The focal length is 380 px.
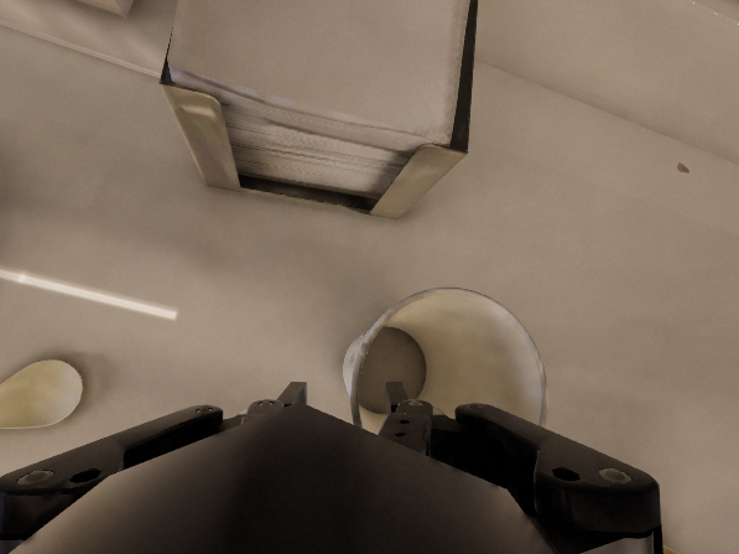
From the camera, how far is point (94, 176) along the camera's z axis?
0.245 meters

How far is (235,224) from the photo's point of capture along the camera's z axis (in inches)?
10.30

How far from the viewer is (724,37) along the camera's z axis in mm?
263

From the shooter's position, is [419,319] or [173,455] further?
[419,319]

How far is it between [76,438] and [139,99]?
21.8 centimetres

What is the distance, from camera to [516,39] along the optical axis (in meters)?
0.299

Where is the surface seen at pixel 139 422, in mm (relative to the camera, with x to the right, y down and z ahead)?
(-139, 87, 232)

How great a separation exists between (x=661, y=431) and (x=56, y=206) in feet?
1.546

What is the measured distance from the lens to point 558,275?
12.39 inches

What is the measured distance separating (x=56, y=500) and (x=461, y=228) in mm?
275

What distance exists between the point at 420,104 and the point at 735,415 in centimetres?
38.5

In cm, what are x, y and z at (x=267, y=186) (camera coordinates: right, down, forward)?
(-7.1, -6.4, 26.8)

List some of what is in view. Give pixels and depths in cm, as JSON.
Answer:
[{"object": "spoon", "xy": [40, 392], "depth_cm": 22.2}, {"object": "metal napkin holder", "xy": [419, 170], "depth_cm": 20.6}]

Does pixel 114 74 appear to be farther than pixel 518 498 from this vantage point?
Yes

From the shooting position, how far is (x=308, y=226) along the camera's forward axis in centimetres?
27.3

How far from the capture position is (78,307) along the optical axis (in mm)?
233

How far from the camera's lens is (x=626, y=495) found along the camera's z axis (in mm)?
75

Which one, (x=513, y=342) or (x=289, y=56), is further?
(x=513, y=342)
